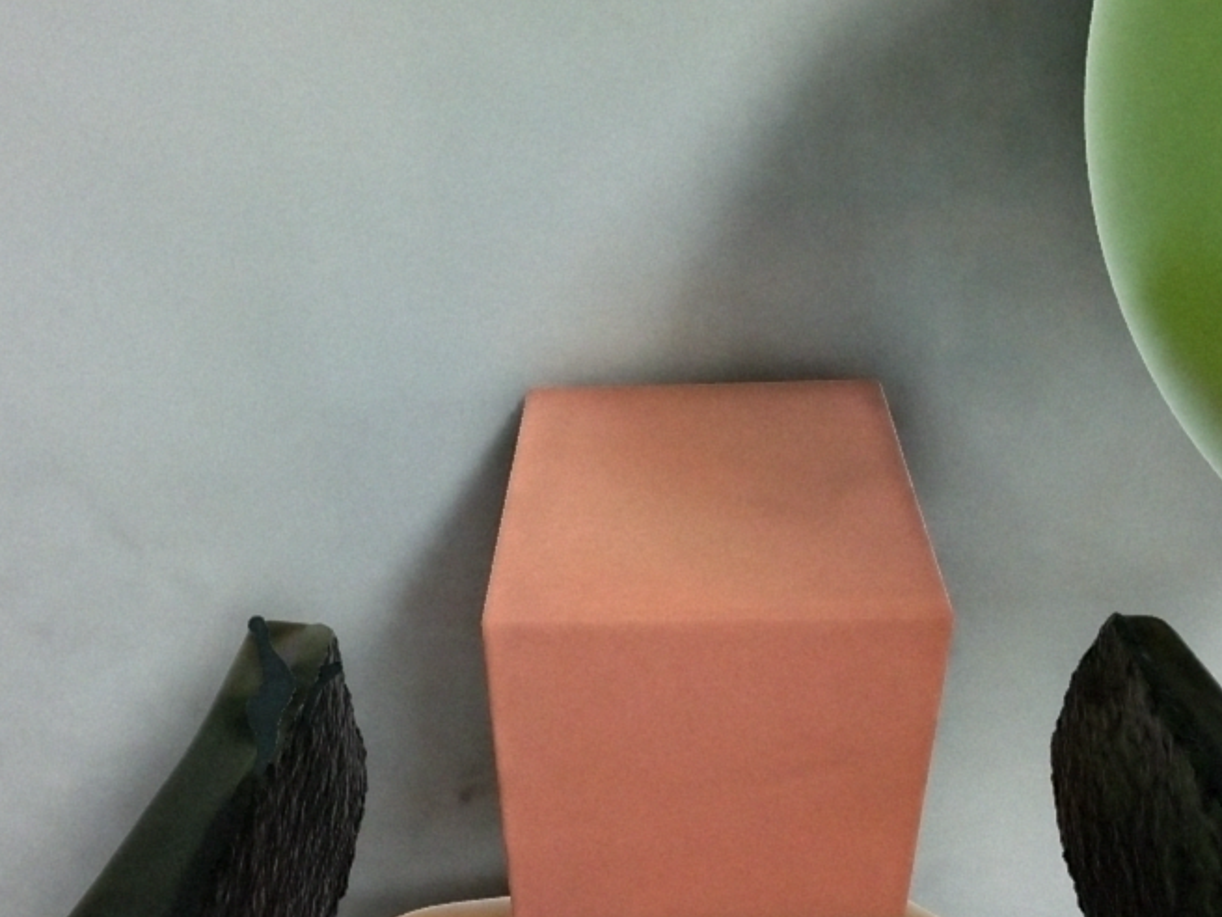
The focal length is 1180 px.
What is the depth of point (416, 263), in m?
0.11
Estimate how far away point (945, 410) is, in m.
0.12
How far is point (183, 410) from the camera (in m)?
0.12
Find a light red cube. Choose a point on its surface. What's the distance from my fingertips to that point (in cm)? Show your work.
Where the fingertips would meet: pixel (710, 679), depth ≈ 10.2 cm
Light red cube: pixel (688, 724), depth ≈ 8.9 cm
Ahead = object depth − fingertip depth = 8.9 − 10.2 = -1.3 cm
Right of the fingertips ≈ -0.2 cm
Down from the fingertips ≈ 0.1 cm
Distance = √(ahead² + right² + down²) = √((-1.3)² + (-0.2)² + 0.1²) = 1.3 cm
